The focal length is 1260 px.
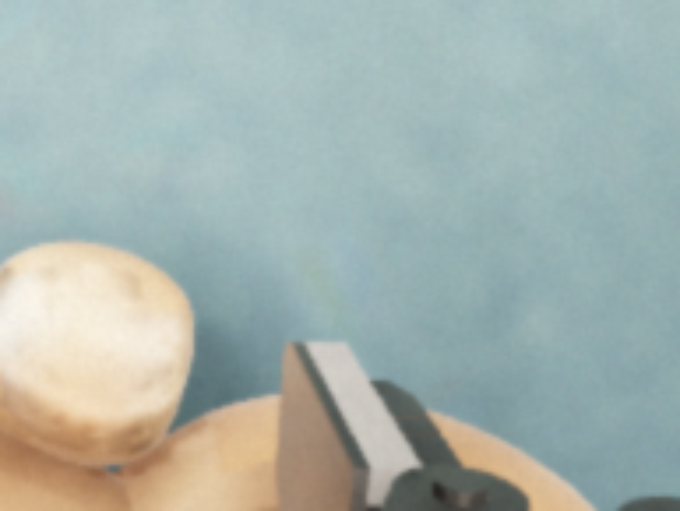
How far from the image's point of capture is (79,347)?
166 mm

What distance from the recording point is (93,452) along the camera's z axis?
178 mm

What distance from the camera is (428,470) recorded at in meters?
0.12

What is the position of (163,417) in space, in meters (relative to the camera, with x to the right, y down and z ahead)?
(-0.025, 0.023, 0.179)

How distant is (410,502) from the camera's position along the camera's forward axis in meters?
0.11

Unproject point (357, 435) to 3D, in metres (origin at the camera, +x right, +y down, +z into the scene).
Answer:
(0.002, 0.018, 0.126)

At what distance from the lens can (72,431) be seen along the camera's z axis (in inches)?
6.80

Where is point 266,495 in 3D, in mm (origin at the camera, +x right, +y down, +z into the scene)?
(-10, 33, 170)

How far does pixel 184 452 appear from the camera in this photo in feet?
0.60

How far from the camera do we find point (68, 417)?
0.560 feet

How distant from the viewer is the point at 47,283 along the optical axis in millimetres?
167

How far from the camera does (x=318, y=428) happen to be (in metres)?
0.14
